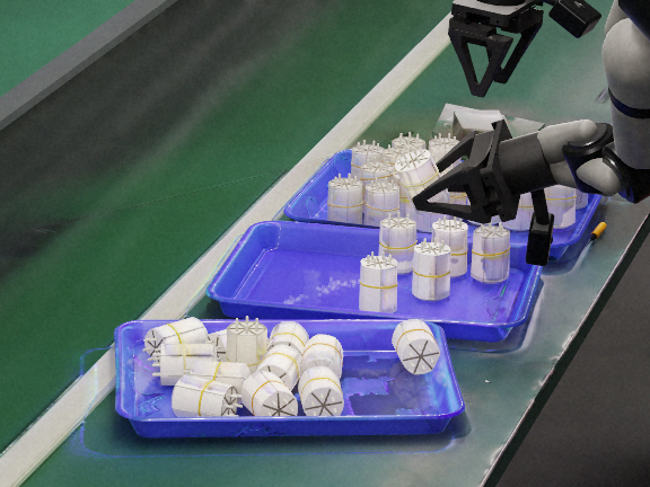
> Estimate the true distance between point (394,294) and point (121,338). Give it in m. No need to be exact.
~0.3 m
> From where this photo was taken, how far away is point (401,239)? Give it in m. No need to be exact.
~3.1 m
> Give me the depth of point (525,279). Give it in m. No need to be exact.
~3.2 m
